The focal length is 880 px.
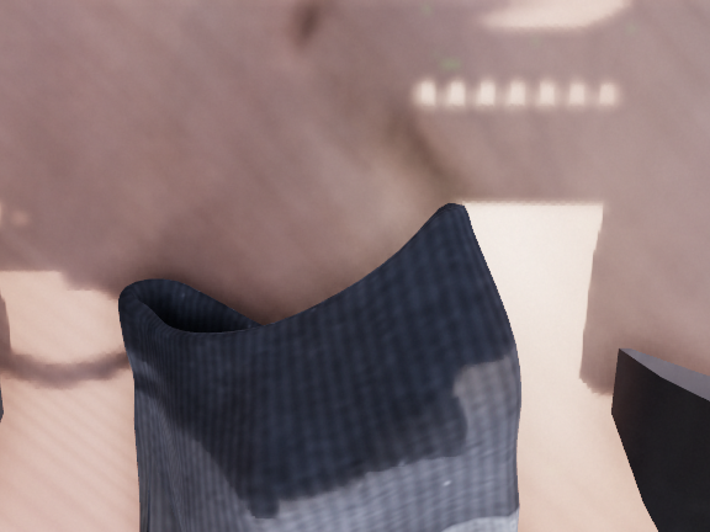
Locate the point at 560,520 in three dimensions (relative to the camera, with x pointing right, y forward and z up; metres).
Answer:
(0.033, 0.146, -0.042)

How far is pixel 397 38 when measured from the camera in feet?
0.393

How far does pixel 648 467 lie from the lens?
4.55 inches

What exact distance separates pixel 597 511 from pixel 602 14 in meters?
0.078

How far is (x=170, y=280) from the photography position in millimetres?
128

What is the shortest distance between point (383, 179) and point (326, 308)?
29 mm

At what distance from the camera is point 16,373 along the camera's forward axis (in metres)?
0.134

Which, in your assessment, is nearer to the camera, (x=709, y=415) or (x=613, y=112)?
(x=709, y=415)

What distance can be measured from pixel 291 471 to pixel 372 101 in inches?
2.03

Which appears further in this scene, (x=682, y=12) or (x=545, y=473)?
(x=545, y=473)

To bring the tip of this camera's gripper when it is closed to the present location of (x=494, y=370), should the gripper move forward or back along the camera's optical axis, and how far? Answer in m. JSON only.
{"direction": "back", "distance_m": 0.026}

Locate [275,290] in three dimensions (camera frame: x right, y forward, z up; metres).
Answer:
(-0.012, 0.131, -0.004)

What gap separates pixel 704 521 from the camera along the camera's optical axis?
4.10 inches

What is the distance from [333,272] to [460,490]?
3.7cm

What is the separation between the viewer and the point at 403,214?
0.128 m

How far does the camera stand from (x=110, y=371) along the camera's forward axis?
134 millimetres

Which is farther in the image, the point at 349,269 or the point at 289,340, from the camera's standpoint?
the point at 349,269

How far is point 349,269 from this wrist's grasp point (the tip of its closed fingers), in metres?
0.019

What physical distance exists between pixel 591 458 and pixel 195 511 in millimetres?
64

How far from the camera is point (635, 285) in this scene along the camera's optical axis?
133mm

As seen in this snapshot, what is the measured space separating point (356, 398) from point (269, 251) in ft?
0.113

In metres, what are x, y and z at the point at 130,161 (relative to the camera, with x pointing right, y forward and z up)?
(-0.032, 0.124, 0.015)

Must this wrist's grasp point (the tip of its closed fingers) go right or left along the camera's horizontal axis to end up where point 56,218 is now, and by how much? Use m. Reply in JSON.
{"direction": "left", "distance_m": 0.037}

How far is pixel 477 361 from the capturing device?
10.1cm

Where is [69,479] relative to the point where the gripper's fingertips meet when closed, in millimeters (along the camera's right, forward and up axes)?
(-39, 14, -17)
